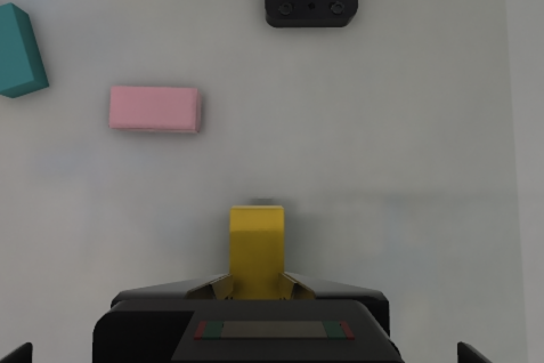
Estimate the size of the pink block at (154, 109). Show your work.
Real size: about 6.5 cm
Edge pixels: (109, 108), (200, 110)
Size in pixels = sqrt((200 - 109)^2 + (110 - 108)^2) = 91 px
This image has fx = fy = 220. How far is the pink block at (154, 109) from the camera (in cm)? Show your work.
Depth = focal length * real size / size in pixels = 220 * 6.5 / 91 = 15.7 cm
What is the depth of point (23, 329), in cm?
16.4
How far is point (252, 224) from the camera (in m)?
0.12
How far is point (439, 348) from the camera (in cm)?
16.3
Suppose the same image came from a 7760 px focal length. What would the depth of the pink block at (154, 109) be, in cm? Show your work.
Depth = focal length * real size / size in pixels = 7760 * 6.5 / 91 = 554.3 cm
